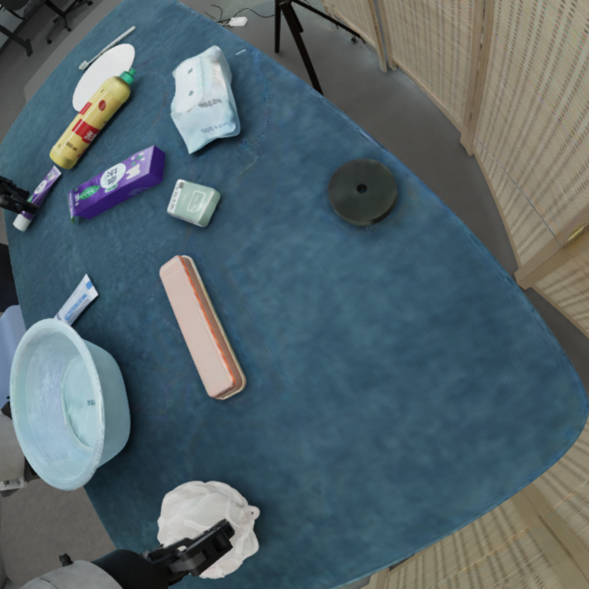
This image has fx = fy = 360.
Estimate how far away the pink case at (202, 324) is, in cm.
46.0
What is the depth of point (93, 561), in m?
0.225
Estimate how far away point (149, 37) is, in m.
0.652
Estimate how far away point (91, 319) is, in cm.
55.8
